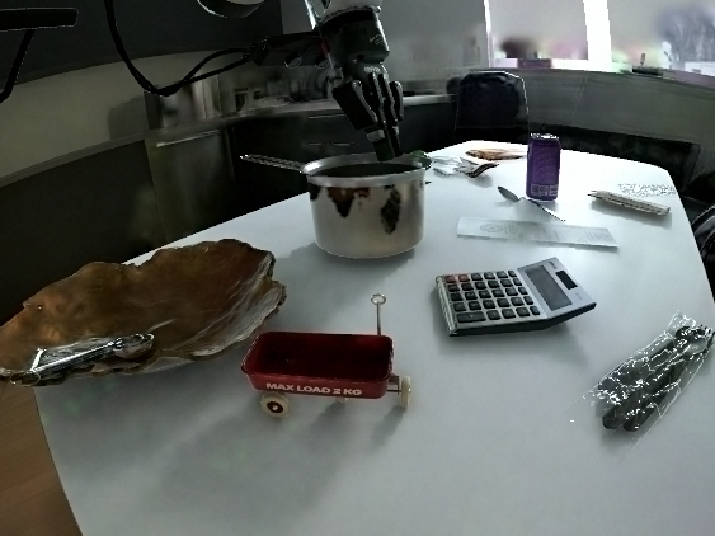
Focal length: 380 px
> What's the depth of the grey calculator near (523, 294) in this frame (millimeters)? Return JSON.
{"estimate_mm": 346}
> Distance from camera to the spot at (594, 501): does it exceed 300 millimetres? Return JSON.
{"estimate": false}
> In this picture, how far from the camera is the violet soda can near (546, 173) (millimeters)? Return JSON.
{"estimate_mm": 625}
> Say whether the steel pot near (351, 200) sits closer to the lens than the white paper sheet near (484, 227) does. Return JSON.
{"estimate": true}
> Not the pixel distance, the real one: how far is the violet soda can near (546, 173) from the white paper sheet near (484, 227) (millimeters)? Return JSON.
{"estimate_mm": 206}
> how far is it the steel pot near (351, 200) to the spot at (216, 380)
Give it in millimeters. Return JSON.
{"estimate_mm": 243}
